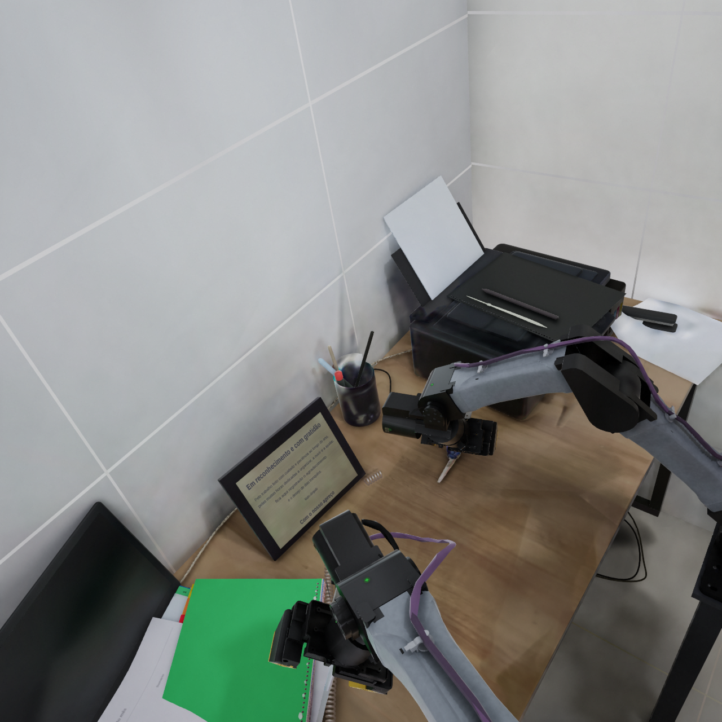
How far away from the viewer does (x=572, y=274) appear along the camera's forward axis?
4.280ft

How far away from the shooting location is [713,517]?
2.815ft

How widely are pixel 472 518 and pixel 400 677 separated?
0.583 m

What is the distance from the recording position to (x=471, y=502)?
1081mm

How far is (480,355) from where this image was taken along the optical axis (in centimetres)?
117.2

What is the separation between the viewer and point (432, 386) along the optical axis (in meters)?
0.921

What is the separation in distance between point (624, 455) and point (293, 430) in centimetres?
60.5

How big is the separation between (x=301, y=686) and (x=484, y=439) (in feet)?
1.599

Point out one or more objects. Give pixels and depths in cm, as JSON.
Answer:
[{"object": "black framed plaque", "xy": [288, 482], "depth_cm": 106.2}, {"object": "black folder cover", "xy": [569, 307], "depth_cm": 122.2}, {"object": "white paper", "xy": [432, 218], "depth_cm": 134.5}, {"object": "black stapler", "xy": [649, 318], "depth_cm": 133.4}, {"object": "black printer", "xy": [431, 331], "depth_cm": 124.5}]

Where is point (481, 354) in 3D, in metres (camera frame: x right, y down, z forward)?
(0.233, -0.013, 1.171)

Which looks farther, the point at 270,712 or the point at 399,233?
the point at 399,233

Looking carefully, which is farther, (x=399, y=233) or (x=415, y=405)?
(x=399, y=233)

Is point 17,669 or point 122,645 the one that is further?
point 122,645

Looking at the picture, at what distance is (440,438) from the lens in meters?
0.968

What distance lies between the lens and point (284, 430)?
105.9 cm

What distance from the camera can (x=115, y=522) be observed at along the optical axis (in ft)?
3.025

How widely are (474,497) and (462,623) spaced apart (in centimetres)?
23.3

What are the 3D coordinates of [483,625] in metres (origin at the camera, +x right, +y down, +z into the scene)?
(0.185, 0.400, 0.916)
